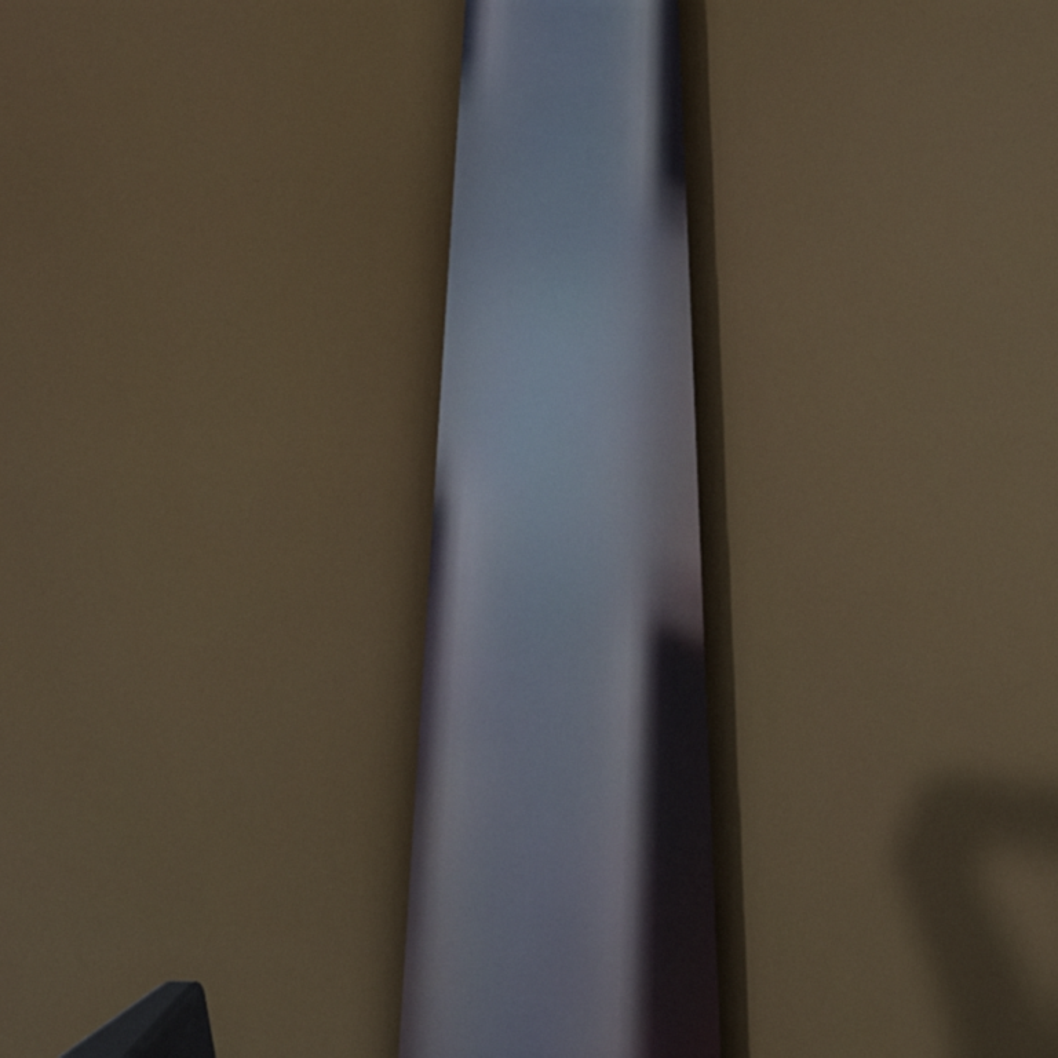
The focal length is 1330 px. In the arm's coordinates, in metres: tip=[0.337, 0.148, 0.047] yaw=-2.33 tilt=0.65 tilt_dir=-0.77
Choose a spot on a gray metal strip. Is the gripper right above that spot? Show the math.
Gray metal strip: at (537, 332)
Where the gripper would land: (637, 951)
Error right in the image ~ -0.018 m
Error up in the image ~ 0.102 m
Image right, in the arm's axes = (cos(yaw), sin(yaw)) = (cos(-2.33), sin(-2.33)) = (-0.688, -0.725)
Image up, in the arm's axes = (-sin(yaw), cos(yaw)) = (0.725, -0.688)
Move = error right * image right + error up * image up = -0.018 * (-0.688, -0.725) + 0.102 * (0.725, -0.688) = (0.086, -0.057) m
Target = tip + move = (0.337, 0.148) + (0.086, -0.057) = (0.423, 0.091) m
Distance to move = sqrt(0.086**2 + (-0.057)**2) = 0.103 m
Lined up (within 0.02 m)? 0.103 >= 0.02, so no
